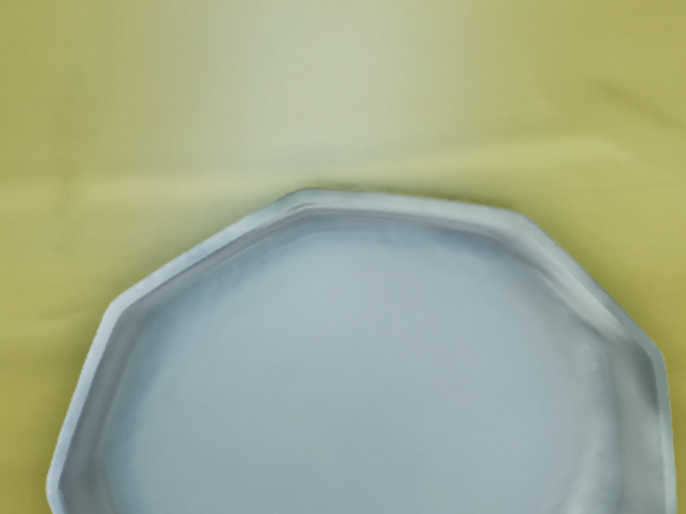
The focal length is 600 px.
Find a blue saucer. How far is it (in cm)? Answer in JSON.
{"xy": [467, 420], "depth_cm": 11.6}
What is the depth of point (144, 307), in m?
0.10
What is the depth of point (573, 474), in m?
0.12
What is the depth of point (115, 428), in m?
0.11
